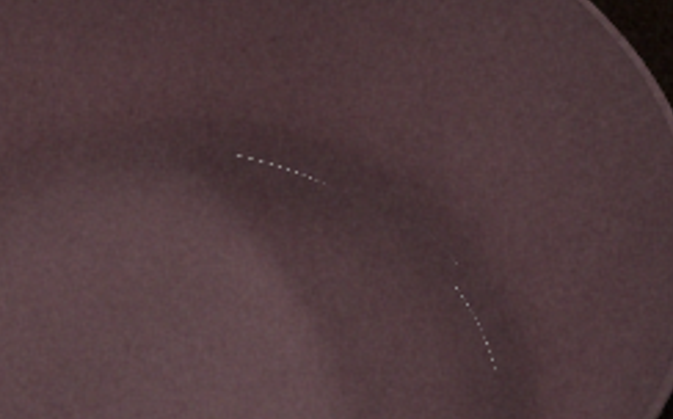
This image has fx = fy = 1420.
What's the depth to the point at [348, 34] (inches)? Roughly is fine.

8 inches

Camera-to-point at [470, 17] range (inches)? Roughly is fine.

8 inches

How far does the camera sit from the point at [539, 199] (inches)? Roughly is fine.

8 inches

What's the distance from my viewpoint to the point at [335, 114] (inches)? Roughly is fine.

9 inches

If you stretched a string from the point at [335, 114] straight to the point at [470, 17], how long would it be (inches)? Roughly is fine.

1 inch

